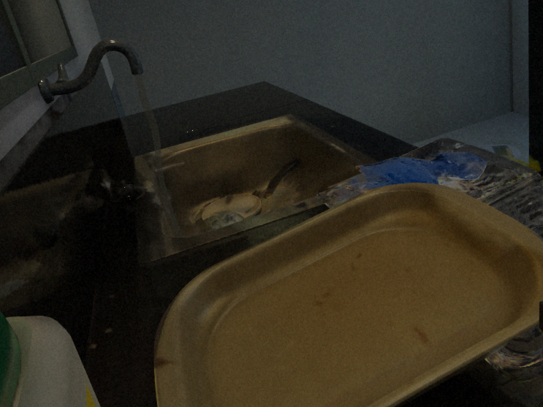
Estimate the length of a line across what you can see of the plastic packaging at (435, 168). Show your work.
Actual span ≈ 15.2 cm
Endpoints: (364, 176), (486, 163)
Span in pixels = √((486 - 364)² + (176 - 163)²) = 123 px
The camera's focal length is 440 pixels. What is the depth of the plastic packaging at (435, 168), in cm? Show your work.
Distance = focal length × actual span / span in pixels = 440 × 15.2 / 123 = 54.4 cm
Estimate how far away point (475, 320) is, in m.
0.338
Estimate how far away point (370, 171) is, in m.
0.595
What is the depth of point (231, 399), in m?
0.347
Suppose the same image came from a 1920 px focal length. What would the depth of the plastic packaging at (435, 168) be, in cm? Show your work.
Distance = focal length × actual span / span in pixels = 1920 × 15.2 / 123 = 237.3 cm
